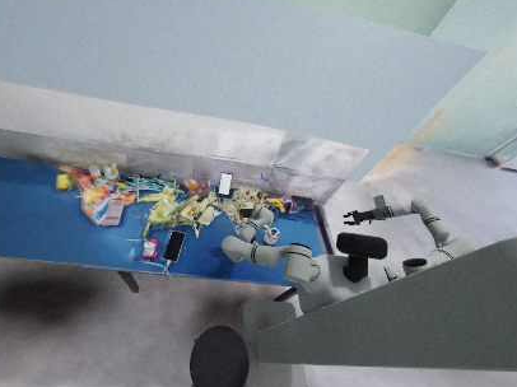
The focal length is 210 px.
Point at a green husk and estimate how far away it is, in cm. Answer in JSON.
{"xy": [164, 209], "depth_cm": 122.5}
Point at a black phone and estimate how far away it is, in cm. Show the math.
Position in the image: (176, 245)
Edges: (169, 260), (178, 231)
Size in pixels = √((178 - 169)² + (260 - 231)²) = 30 px
Real size ≈ 16.2 cm
Distance from the camera = focal length × real size / size in pixels = 210 × 16.2 / 30 = 113.4 cm
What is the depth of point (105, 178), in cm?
128.7
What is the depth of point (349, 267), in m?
0.72
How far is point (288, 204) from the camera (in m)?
1.44
